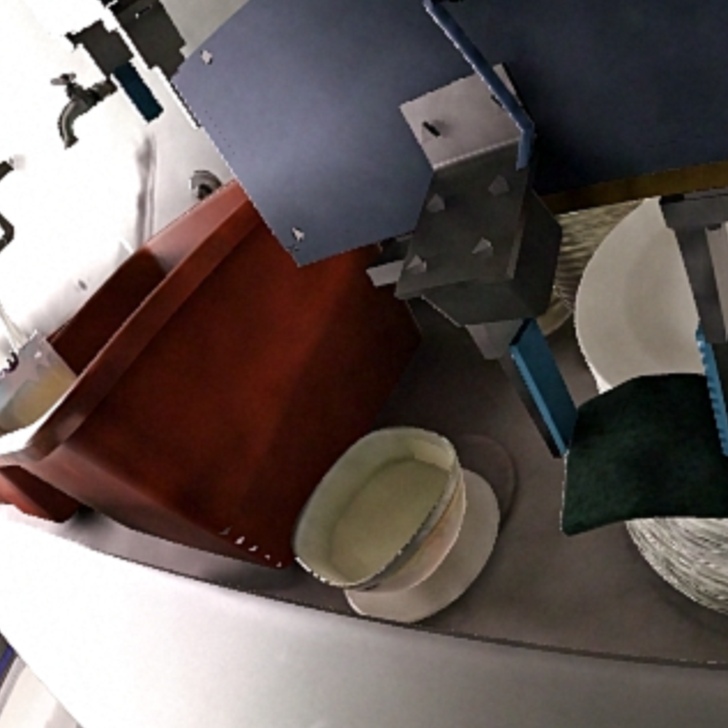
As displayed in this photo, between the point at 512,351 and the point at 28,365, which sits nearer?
the point at 512,351

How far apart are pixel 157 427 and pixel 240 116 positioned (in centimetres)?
32.8

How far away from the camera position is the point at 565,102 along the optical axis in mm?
104

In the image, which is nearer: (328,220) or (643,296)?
(328,220)

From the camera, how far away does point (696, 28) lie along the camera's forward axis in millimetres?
79

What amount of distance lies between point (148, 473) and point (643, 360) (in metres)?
0.362

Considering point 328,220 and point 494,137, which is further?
point 328,220

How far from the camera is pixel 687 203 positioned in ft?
0.343

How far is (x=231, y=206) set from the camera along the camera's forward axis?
75.6 centimetres

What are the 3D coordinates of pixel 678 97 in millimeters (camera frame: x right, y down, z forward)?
(55, -51, 90)

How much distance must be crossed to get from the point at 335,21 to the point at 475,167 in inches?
1.84

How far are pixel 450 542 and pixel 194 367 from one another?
24.0 cm

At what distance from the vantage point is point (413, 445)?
46.5cm

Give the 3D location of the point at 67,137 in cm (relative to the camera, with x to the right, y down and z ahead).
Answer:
(-33.3, -26.0, 57.8)

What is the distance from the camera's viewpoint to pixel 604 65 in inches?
3.71

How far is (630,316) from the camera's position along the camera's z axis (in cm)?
29.0

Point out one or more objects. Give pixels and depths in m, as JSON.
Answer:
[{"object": "dark green scouring sponge", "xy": [646, 443], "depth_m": 0.168}]

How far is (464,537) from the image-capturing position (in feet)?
1.409
